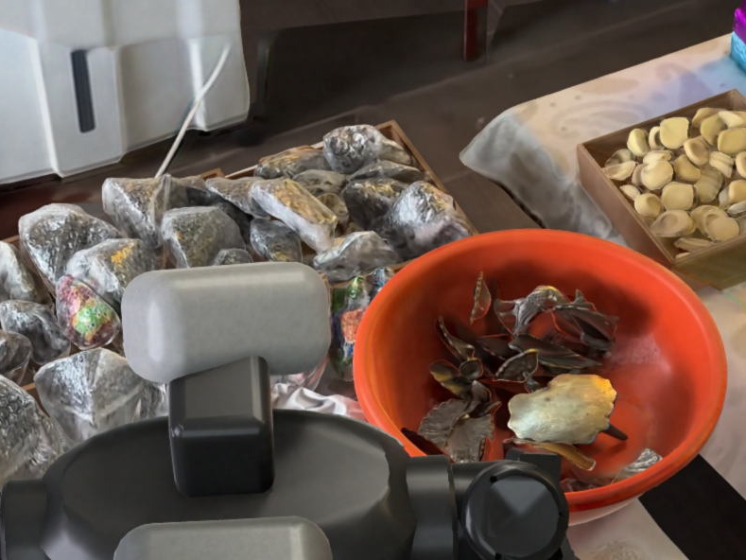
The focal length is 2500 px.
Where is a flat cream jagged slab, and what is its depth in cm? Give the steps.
Pixel: (565, 418)
Edges: (508, 406), (613, 411)
Size in pixels = √((613 − 508)² + (411 − 406)²) = 105 px
Actual size ≈ 11.7 cm
Distance from the camera = focal length × actual size ÷ size in pixels = 2500 × 11.7 ÷ 105 = 278.6 cm
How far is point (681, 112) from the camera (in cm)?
309.0
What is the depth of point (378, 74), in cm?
430.3
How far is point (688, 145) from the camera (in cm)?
302.8
